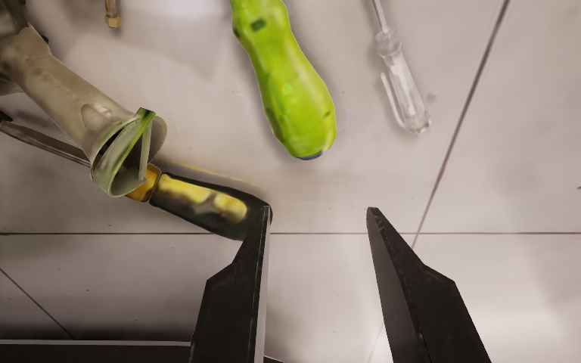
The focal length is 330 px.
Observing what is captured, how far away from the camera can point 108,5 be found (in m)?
0.168

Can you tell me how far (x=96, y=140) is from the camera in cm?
13.2

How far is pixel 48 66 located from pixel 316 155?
13.7 centimetres

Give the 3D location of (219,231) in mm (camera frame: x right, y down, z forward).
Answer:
(-53, 37, 249)

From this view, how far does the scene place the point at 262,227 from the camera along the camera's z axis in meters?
0.094

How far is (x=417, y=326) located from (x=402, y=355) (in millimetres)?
12

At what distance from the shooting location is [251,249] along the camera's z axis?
8.6cm

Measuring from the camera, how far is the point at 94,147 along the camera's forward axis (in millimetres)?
132

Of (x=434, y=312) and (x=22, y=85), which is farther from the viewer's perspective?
(x=22, y=85)

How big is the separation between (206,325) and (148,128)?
0.319 ft

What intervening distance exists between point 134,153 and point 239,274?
11.0cm

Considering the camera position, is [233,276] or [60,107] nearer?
[233,276]

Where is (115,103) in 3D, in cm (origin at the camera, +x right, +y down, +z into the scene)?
(-7.7, -3.4, 14.6)

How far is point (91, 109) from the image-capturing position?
0.454 ft

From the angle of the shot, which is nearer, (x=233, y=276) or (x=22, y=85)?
(x=233, y=276)

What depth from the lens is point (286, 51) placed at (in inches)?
6.71

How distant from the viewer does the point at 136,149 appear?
16.0 cm
